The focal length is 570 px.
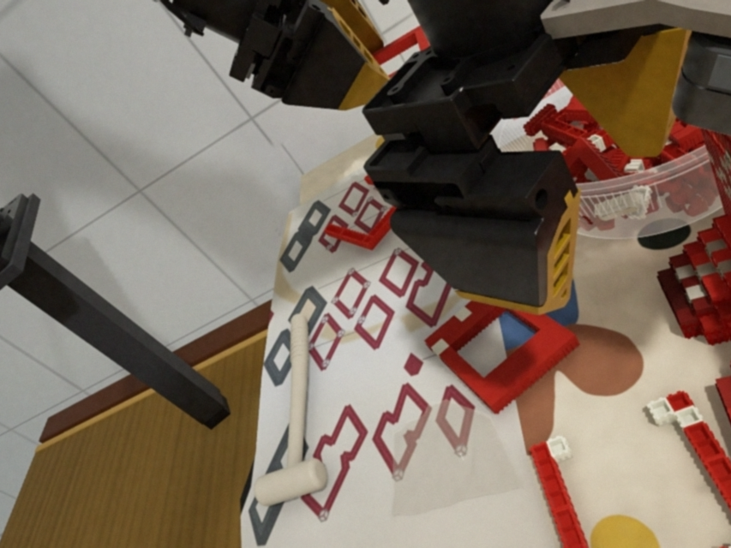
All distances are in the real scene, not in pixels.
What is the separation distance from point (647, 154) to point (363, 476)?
21.8 cm

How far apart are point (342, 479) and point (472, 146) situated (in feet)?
0.748

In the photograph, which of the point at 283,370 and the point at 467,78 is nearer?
the point at 467,78

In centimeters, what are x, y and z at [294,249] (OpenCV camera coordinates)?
(-6.5, -2.2, 52.7)

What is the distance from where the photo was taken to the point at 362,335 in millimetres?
401

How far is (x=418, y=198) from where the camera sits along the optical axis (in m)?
0.199

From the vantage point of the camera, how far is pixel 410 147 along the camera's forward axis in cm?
19.4

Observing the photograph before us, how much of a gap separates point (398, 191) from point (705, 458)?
0.546ft

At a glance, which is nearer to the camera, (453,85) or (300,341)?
(453,85)

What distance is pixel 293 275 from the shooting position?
1.638ft

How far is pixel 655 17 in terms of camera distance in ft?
0.432

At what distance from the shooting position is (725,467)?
0.763 ft

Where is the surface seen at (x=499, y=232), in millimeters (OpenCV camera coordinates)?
(39, -12, 169)

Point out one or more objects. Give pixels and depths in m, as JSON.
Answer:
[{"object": "clear plastic container", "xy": [686, 177], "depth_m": 0.284}, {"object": "small clear bag", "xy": [446, 434], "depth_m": 0.304}, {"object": "small white plastic mallet", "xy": [284, 484], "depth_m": 0.326}]

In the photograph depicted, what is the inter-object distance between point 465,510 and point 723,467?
112 millimetres

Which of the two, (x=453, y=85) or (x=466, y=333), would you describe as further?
(x=466, y=333)

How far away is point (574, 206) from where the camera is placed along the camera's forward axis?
6.82 inches

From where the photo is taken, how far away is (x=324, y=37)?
0.337 m
